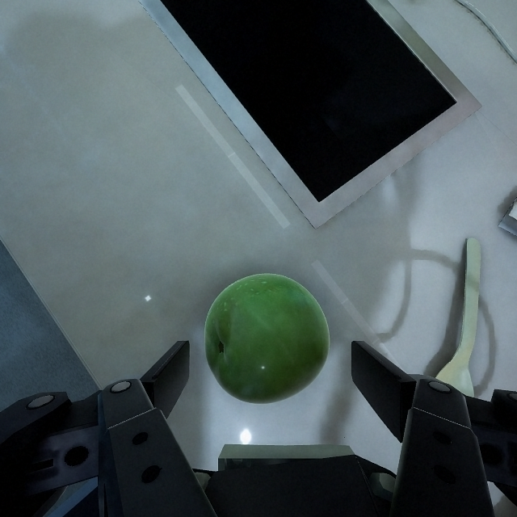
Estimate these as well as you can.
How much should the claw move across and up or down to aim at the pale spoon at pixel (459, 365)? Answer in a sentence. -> Lining the jaws up with the pale spoon at pixel (459, 365) requires a translation of 5.6 inches right and 1.0 inches down.
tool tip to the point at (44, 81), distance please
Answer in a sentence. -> The straight-line distance between the gripper tips and the point at (44, 81) is 11.0 inches.
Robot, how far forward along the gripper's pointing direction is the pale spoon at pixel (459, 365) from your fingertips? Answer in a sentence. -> The approach depth from the fingertips to the pale spoon at pixel (459, 365) is about 1.2 inches.
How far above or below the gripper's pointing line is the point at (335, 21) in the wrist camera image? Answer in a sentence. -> In the eye-in-hand camera, the up/down gap between the gripper's aim and the point at (335, 21) is 12.0 inches up.
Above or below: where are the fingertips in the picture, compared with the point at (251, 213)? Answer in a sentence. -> The fingertips appear below the point at (251, 213) in the picture.
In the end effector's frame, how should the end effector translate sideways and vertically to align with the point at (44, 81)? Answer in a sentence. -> The sideways and vertical offset from the gripper's axis to the point at (44, 81) is 7.3 inches left and 7.9 inches up.
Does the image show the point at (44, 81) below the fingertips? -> No.
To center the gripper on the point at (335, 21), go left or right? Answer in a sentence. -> Horizontally, the point at (335, 21) is offset from the gripper to the right.
